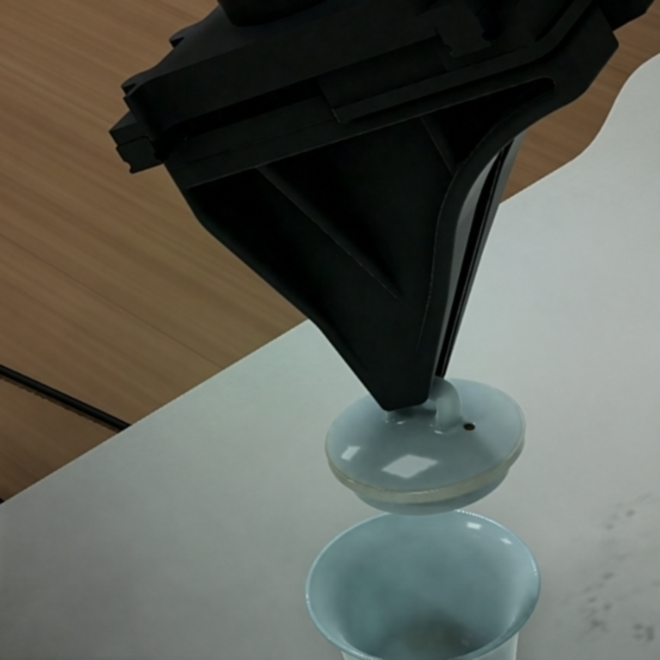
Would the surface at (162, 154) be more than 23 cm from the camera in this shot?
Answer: Yes
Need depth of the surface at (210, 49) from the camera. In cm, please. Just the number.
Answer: 45.2
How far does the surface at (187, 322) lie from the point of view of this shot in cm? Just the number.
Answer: 204.4
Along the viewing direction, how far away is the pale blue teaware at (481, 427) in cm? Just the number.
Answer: 52.2
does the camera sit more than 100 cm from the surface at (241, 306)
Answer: Yes
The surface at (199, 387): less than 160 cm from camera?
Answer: Yes
